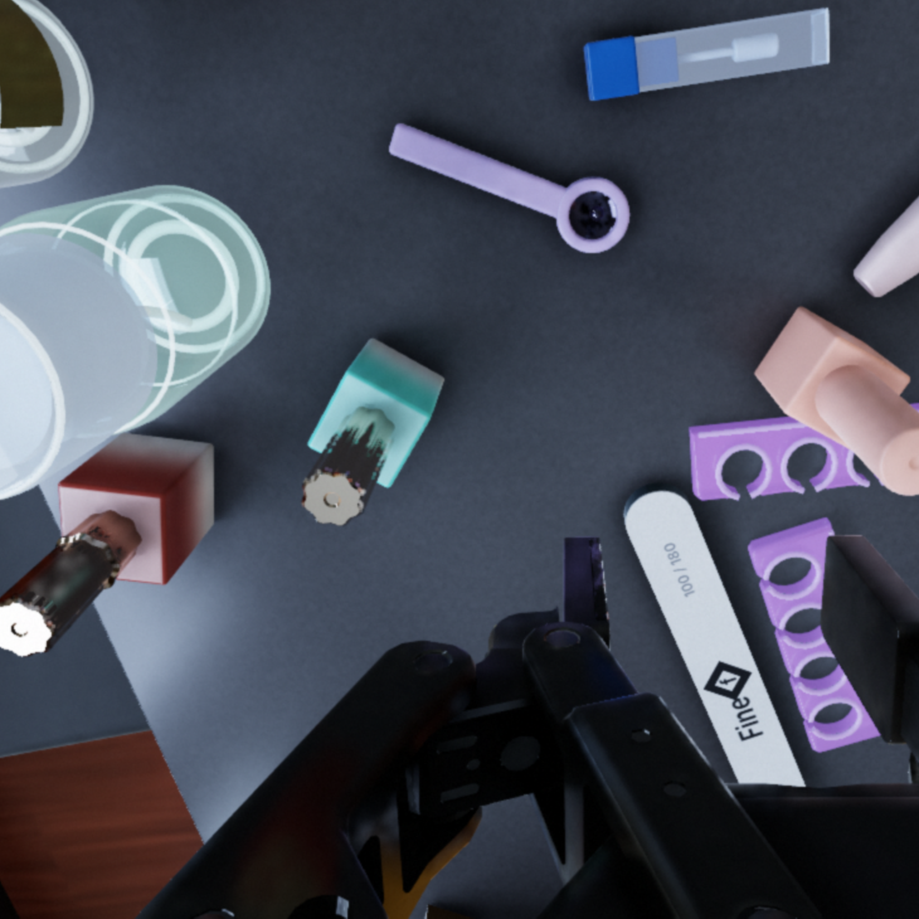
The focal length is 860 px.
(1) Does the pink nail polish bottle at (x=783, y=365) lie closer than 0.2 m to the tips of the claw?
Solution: yes
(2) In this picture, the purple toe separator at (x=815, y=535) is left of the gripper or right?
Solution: It's right for the purple toe separator at (x=815, y=535).
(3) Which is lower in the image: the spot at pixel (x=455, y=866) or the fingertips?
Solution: The spot at pixel (x=455, y=866) is lower in the image.
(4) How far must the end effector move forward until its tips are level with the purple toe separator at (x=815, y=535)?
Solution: Approx. 0.110 m.
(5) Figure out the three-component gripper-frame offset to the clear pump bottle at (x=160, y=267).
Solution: I'd say 0.121 m left, 0.057 m up and 0.038 m forward.
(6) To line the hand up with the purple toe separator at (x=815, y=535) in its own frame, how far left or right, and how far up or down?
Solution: The in-plane displacement from the gripper axis to the purple toe separator at (x=815, y=535) amounts to 0.055 m right and 0.037 m down.
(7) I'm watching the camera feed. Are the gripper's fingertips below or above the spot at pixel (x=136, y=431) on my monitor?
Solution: In the image, the gripper's fingertips are below the spot at pixel (x=136, y=431).
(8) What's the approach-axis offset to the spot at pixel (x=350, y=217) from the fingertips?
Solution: Something like 0.106 m.
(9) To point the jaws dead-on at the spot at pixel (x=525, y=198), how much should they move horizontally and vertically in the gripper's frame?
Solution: To line the gripper up with the spot at pixel (x=525, y=198) in its own frame, it should move 0.041 m left and 0.071 m up.
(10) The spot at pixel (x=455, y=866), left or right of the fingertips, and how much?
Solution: It's 0.071 m left.
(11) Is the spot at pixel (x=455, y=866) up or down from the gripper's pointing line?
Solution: In the gripper's own frame, the vertical direction toward the spot at pixel (x=455, y=866) is down.
